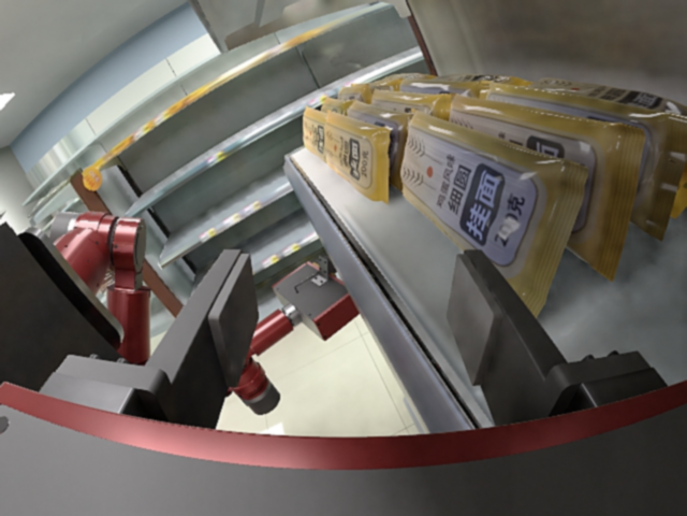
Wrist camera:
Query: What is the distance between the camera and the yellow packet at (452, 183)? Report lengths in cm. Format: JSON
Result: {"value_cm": 24}
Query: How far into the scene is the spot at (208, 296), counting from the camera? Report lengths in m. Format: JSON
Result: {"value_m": 0.09}
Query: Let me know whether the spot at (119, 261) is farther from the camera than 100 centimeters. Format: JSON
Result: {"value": false}
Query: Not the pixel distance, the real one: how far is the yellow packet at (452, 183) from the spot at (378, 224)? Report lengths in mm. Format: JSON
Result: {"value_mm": 117}
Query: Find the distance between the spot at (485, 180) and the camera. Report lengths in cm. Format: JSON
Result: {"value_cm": 20}
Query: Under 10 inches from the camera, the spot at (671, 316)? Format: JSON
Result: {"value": true}
